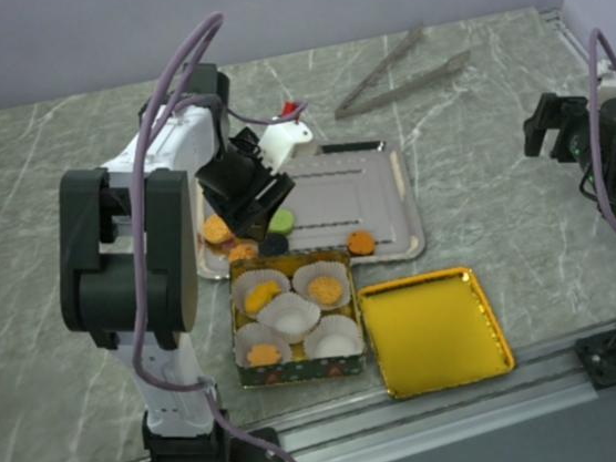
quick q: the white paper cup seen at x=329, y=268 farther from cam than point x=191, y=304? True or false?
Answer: true
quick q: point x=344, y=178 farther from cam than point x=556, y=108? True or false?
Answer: true
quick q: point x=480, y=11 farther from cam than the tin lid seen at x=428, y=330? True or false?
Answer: true
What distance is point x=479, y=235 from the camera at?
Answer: 1070 mm
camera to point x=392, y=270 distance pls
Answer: 1033 mm
